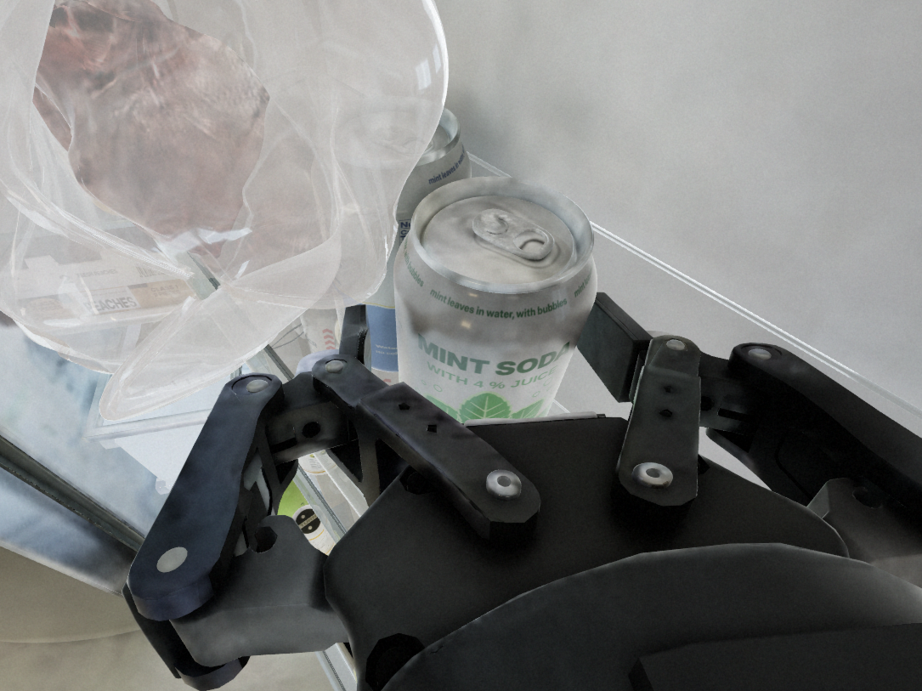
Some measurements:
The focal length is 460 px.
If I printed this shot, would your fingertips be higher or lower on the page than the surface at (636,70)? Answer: Lower
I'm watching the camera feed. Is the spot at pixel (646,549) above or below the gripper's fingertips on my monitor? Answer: Below
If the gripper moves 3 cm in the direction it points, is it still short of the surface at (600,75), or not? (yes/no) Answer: No
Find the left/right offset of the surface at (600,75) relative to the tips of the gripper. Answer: Right: 4.1 cm
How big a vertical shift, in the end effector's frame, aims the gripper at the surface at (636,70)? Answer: Up: 7.8 cm
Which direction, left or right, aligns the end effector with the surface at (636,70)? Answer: Right
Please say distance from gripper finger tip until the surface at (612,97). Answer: ~8.4 cm
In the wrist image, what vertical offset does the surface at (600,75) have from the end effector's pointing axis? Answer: Up: 7.7 cm
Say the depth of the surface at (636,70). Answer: ~14.0 cm
